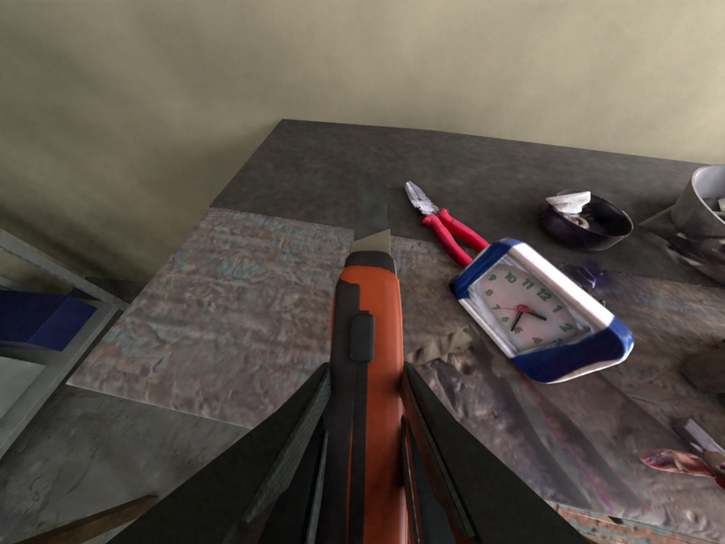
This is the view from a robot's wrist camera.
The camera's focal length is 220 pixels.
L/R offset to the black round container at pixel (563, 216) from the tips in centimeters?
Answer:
From here, 25.9cm right.
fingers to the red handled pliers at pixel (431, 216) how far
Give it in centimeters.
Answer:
Something like 26.7cm.
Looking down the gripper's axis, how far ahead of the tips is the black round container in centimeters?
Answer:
24.2cm in the pointing direction.
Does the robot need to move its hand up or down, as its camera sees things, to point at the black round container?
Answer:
Up, as the camera sees it.
